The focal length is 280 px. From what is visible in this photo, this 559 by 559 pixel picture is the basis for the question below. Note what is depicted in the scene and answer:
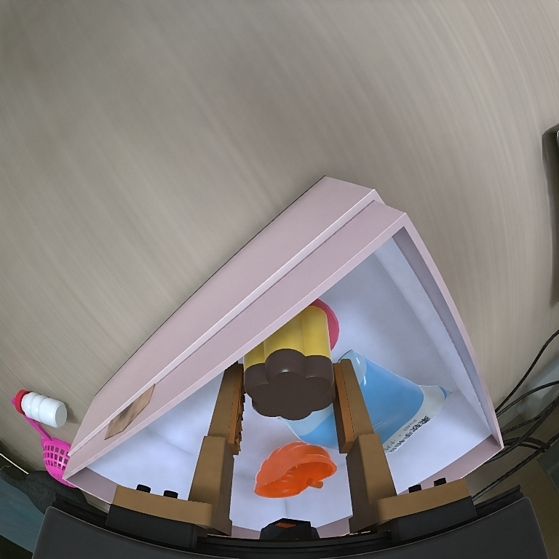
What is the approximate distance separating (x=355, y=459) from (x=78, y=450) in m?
0.137

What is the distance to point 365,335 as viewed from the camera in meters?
0.146

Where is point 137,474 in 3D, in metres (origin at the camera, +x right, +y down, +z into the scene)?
(-0.091, 0.126, 0.133)

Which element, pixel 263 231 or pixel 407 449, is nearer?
pixel 263 231

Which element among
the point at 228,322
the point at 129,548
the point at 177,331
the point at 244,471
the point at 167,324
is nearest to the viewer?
the point at 129,548

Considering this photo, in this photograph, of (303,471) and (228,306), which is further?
(303,471)

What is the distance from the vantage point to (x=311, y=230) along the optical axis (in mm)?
77

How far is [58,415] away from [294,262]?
0.695ft

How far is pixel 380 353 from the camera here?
6.03 inches

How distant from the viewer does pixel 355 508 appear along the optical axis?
66 mm

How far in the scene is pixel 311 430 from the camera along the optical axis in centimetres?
13.8

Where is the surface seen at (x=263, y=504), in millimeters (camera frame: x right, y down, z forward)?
(-14, 199, 190)

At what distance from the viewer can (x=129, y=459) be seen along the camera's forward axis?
0.449 feet

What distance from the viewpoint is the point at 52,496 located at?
0.168 m

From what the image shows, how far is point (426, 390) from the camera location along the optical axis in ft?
0.508

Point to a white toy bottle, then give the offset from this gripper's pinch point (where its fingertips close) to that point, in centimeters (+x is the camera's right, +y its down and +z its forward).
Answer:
[46,415], offset (-17.4, 6.2, 2.7)

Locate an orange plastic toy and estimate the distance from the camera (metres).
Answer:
(284, 473), 0.153 metres

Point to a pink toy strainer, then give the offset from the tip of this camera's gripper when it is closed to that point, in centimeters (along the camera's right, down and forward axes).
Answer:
(55, 470), offset (-21.9, 14.6, 5.1)

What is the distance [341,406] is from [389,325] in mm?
71

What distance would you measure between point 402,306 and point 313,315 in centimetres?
6.3
